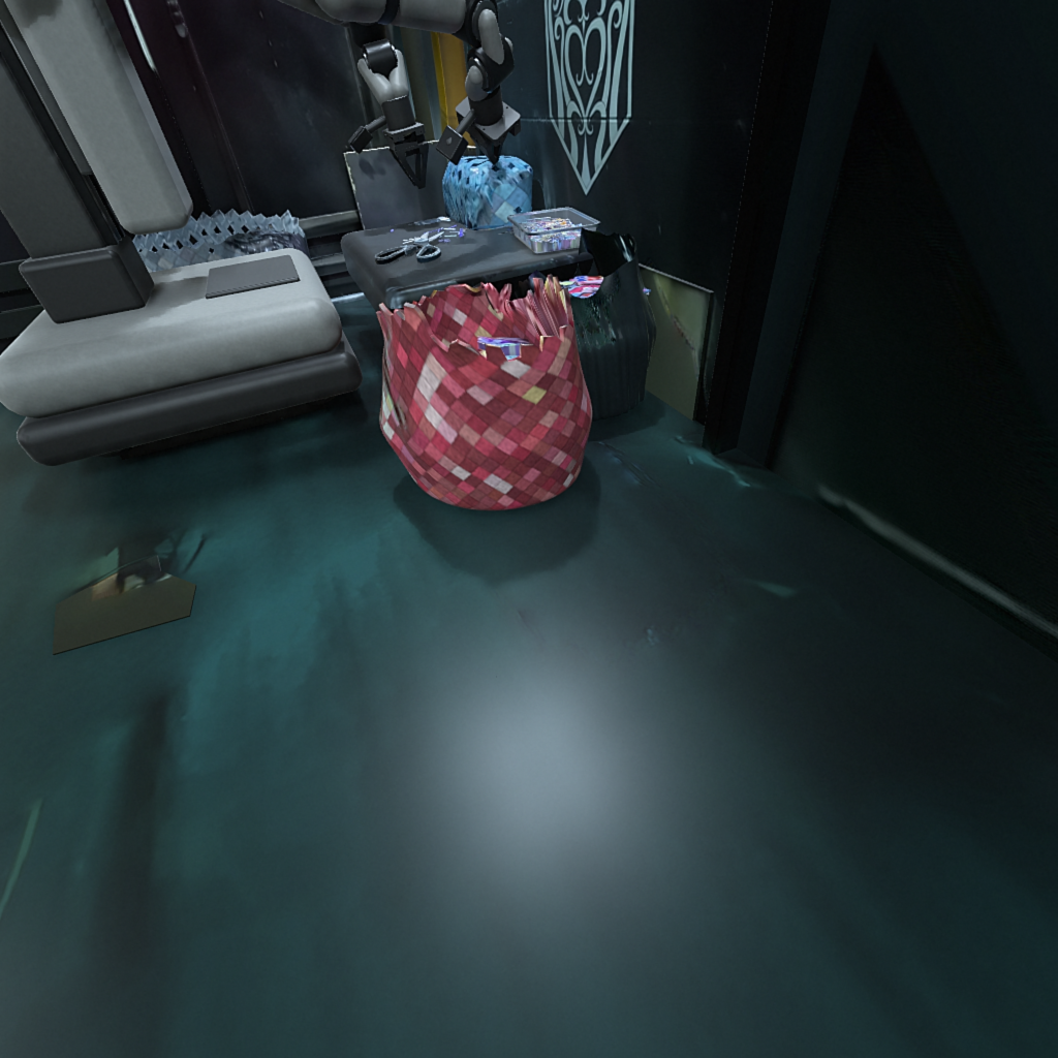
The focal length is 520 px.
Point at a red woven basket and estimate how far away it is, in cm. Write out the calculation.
Pixel: (467, 450)
Endpoints: (380, 408), (585, 385)
Size in pixels = √((585 − 380)² + (408 − 385)²) = 206 px
Real size ≈ 25.4 cm
Depth = focal length × real size ÷ size in pixels = 520 × 25.4 ÷ 206 = 64.1 cm
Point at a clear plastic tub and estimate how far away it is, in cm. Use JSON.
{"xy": [550, 244], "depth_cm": 85.1}
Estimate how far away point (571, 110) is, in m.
0.864
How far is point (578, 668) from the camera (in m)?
0.496
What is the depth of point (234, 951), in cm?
35.1
